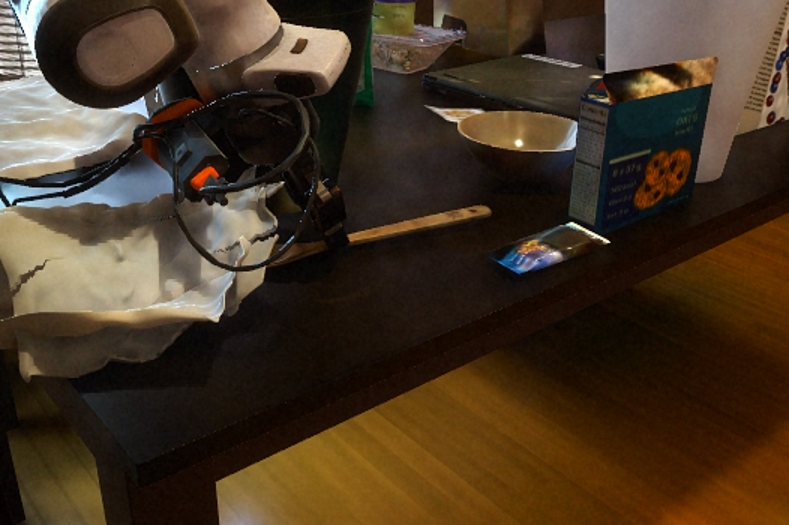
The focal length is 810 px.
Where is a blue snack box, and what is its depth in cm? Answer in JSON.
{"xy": [665, 104], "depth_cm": 86.1}
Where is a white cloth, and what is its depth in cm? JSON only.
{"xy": [42, 272], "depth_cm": 60.2}
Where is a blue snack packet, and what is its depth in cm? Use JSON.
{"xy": [569, 239], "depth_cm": 81.5}
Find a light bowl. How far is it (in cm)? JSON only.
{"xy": [503, 134], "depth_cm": 106.6}
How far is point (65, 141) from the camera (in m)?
1.056
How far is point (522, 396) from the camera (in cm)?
188.4
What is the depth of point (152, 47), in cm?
58.5
